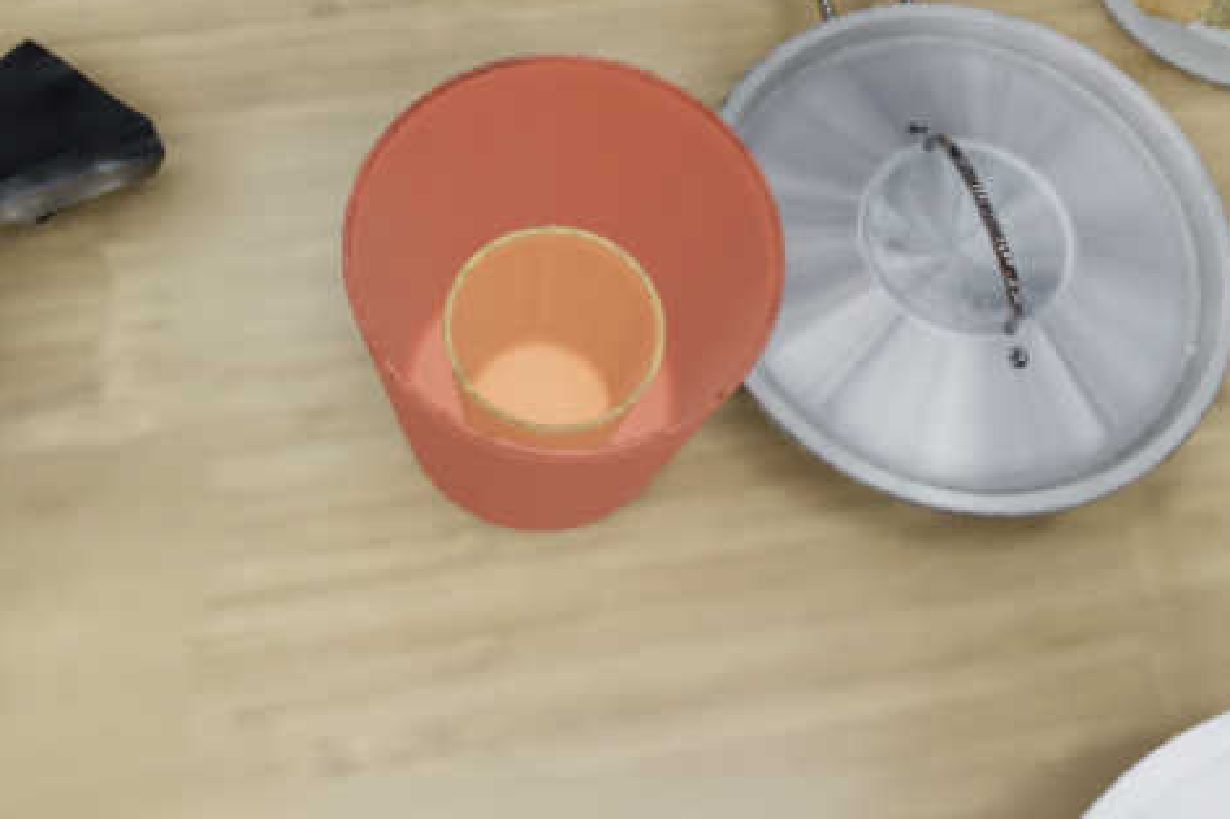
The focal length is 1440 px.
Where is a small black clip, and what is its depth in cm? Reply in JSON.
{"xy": [100, 144], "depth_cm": 31.6}
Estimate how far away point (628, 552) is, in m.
0.306
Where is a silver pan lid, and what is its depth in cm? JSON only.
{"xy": [1080, 339], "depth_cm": 30.3}
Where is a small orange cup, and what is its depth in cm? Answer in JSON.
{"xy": [568, 373], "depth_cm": 31.5}
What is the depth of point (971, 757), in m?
0.294
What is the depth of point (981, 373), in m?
0.298
